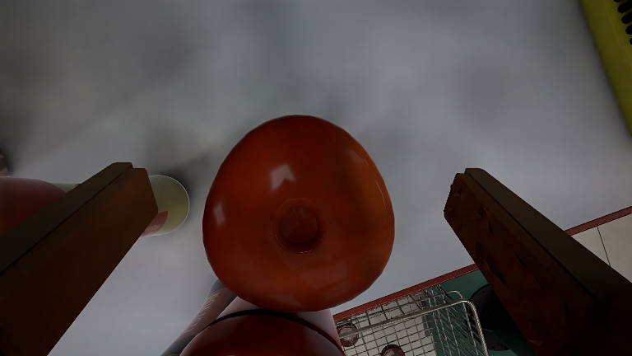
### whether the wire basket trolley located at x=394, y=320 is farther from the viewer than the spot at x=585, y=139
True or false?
True.

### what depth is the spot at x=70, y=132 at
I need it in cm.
18.3

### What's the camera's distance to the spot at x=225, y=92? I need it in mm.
186

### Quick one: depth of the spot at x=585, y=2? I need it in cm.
18.8

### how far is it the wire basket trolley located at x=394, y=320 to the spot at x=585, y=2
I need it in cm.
48.6

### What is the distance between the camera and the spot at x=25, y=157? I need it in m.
0.182

